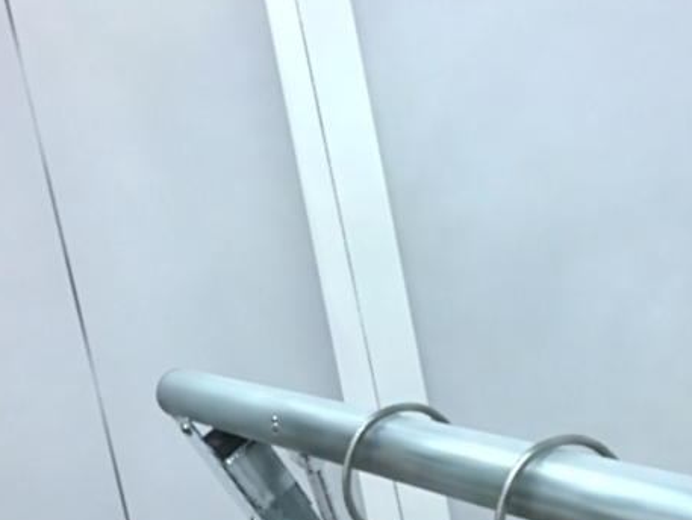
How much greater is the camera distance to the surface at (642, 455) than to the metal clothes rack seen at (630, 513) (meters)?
around 0.806 m
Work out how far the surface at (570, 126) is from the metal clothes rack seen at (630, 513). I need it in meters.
around 0.802 m
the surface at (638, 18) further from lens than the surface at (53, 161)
no
